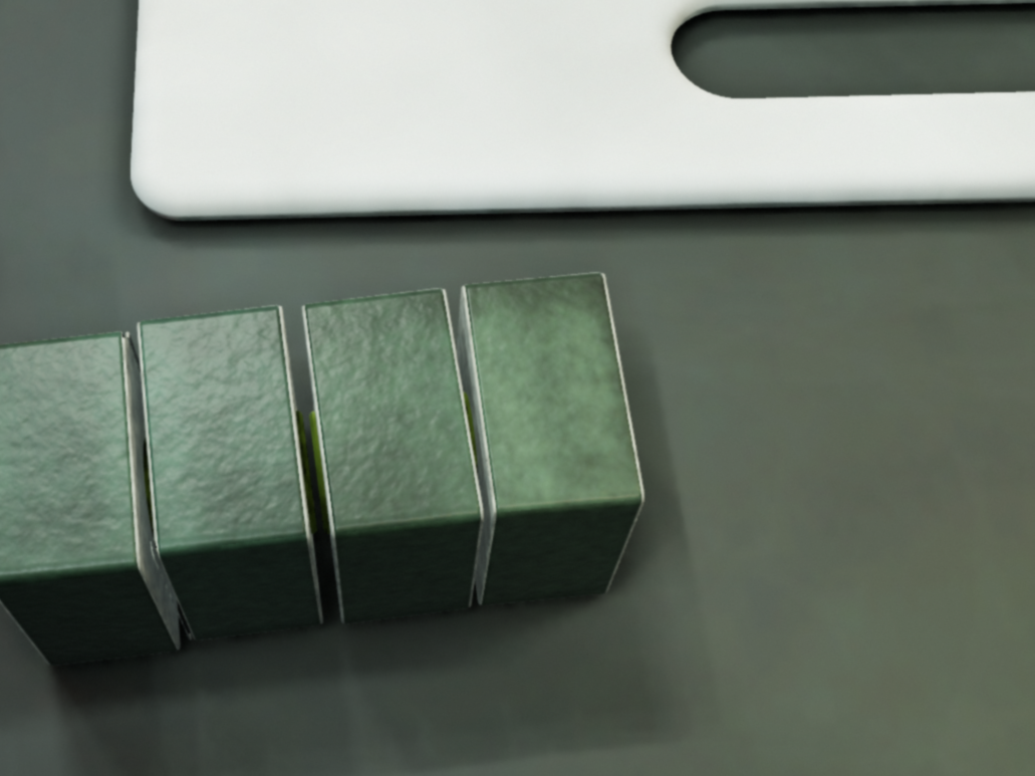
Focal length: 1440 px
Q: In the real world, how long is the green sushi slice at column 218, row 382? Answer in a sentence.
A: That's around 49 mm.
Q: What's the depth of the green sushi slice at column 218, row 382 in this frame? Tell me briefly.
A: Maybe 198 mm.
